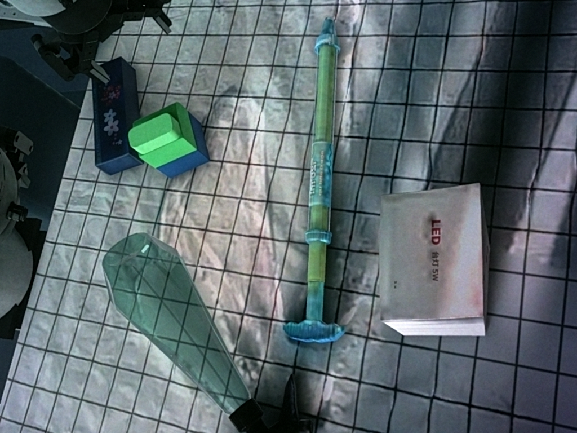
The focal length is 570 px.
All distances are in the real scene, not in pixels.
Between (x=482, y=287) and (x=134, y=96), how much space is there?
0.593m

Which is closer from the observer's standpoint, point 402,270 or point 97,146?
point 402,270

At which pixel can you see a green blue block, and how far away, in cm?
[173,141], 69.7 cm

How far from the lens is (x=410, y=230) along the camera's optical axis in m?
0.430

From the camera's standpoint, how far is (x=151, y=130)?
68.7 cm

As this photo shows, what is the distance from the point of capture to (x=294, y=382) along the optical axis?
0.634 m

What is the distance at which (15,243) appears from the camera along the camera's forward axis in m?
0.796

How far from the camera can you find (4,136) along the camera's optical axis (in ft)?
1.412

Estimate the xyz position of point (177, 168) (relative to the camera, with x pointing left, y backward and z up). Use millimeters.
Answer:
(147, -755, 63)

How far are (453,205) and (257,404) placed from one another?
13.22 inches

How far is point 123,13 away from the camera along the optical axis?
0.586 metres

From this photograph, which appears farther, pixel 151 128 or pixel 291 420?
pixel 151 128

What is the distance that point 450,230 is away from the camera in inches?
16.57

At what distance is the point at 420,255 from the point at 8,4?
0.823m

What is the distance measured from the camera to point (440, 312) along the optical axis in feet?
1.341

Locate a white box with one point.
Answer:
(420, 233)

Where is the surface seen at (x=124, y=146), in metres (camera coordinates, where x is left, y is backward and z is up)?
(0.220, -0.768, 0.093)

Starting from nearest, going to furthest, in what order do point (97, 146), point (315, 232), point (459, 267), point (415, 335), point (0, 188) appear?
point (0, 188) → point (459, 267) → point (415, 335) → point (315, 232) → point (97, 146)

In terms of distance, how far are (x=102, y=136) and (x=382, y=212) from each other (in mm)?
487
